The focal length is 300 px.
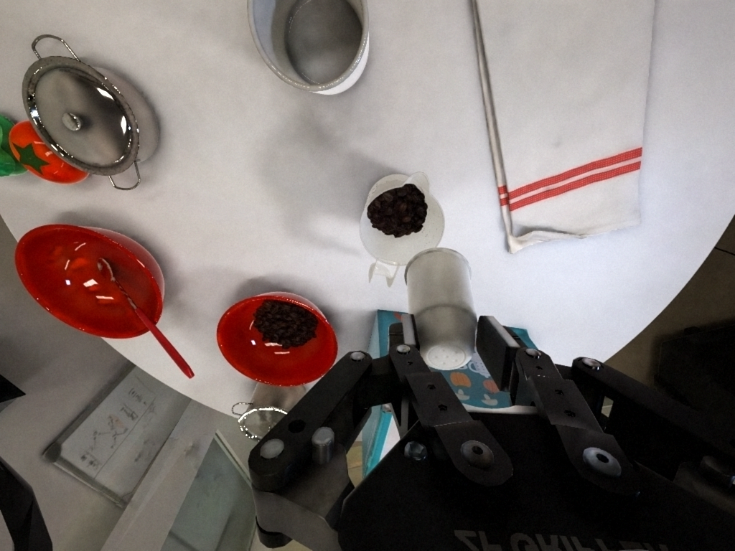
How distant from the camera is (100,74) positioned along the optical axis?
26.5 cm

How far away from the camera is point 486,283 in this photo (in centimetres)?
42.0

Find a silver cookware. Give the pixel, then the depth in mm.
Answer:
(80, 120), 277 mm

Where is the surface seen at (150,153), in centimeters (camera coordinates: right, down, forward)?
(-23.9, -13.4, 33.0)

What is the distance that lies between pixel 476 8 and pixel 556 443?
1.140 ft

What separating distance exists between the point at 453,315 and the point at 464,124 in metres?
0.25

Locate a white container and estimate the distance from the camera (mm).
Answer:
(445, 312), 157 mm

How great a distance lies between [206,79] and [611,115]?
16.23 inches

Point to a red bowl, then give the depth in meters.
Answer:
[247, 346], 0.446 meters

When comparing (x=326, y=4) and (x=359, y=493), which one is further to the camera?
(x=326, y=4)

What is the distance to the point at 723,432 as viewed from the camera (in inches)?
3.12

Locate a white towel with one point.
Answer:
[599,59]

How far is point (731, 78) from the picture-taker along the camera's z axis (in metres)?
0.30

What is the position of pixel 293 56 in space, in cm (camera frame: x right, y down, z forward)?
(-7.1, -20.9, 28.6)

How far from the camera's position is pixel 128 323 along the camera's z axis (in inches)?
16.17

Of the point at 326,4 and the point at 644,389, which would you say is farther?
the point at 326,4

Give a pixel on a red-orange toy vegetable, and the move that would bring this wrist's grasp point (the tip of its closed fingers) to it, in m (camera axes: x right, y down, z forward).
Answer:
(35, 160), offset (-0.373, -0.145, 0.132)

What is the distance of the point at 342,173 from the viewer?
34.7 cm

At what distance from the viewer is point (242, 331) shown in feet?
1.43

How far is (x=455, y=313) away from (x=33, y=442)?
1.31 meters

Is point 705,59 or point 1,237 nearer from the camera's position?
point 705,59

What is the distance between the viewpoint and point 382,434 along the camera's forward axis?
0.33 meters
